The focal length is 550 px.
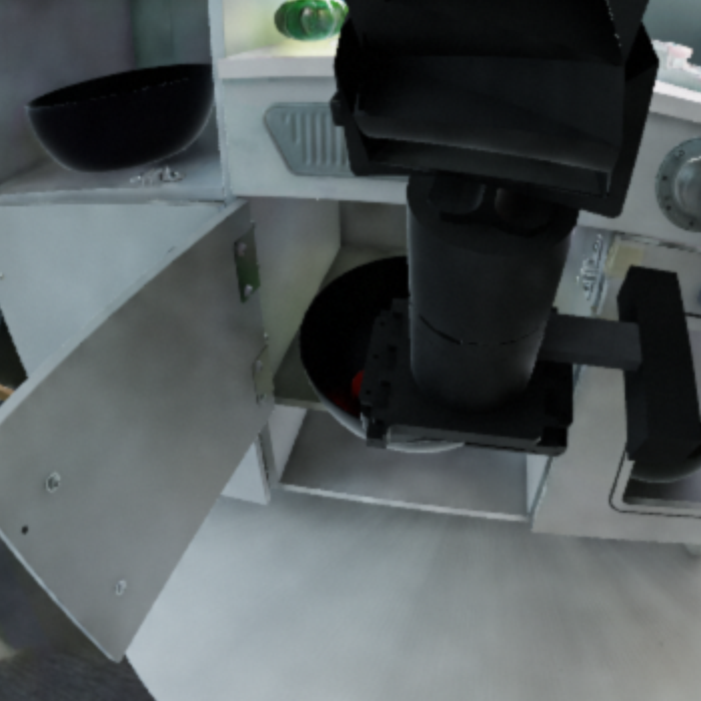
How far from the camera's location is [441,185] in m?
0.168

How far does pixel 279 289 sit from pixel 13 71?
1.057 ft

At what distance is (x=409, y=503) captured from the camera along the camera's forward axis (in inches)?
19.54

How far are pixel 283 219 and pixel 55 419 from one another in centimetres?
27.9

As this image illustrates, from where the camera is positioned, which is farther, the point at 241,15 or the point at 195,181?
the point at 195,181

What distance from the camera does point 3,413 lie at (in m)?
0.190

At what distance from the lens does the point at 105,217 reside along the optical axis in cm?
35.9

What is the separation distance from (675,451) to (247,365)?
0.932 feet

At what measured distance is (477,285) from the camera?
16.7 centimetres

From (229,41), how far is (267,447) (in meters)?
0.336

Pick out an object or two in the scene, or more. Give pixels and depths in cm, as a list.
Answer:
- black bowl (135,135): 36.3 cm

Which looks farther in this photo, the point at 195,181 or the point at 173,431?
the point at 195,181

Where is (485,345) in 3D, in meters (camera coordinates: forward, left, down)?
(0.194, -0.048, -0.002)

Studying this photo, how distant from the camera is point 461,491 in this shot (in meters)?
0.504

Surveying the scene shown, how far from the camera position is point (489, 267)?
15.9cm

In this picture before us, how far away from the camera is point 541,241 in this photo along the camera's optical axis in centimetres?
15.6

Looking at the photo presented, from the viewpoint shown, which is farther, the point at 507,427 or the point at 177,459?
the point at 177,459

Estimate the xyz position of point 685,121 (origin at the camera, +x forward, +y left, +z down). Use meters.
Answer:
(0.248, -0.182, -0.130)
